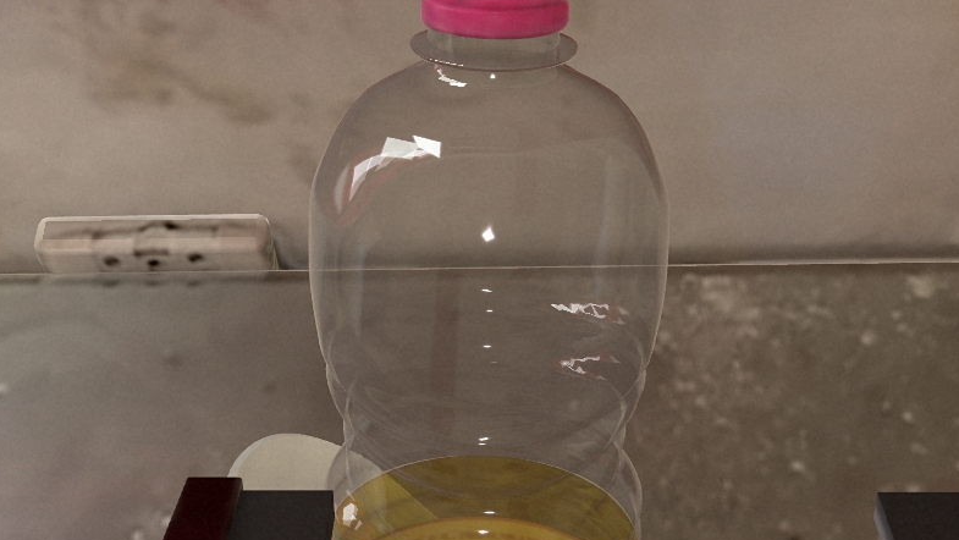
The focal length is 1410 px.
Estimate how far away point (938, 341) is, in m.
0.486
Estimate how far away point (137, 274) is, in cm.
49.9
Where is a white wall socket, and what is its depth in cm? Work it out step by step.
Position in the image: (104, 253)
Edges: (34, 245), (273, 241)
Size in the image = √((273 - 34)² + (245 - 241)²) = 239 px
Physical size ≈ 8.3 cm
Distance from the camera = focal length · physical size / size in the image = 1410 · 8.3 / 239 = 49.0 cm
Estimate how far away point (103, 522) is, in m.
0.443
